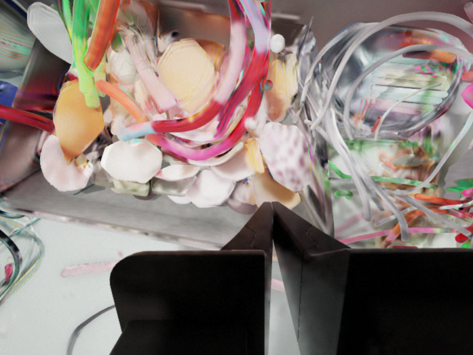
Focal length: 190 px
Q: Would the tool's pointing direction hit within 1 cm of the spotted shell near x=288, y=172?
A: no
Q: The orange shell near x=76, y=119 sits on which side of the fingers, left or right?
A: left
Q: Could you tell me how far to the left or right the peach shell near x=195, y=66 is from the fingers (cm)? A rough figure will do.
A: left 6 cm
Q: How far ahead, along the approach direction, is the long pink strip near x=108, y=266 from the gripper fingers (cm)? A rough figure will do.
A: around 4 cm
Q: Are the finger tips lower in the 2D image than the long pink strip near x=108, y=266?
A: no
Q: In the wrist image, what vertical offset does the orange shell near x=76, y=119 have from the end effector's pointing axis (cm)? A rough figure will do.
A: up 5 cm
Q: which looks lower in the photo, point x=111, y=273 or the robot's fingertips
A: point x=111, y=273
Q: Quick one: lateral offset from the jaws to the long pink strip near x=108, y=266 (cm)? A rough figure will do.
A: left 13 cm
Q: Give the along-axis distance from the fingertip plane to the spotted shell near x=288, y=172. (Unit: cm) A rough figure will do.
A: around 5 cm
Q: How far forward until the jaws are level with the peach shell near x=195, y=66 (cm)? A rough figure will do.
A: around 7 cm
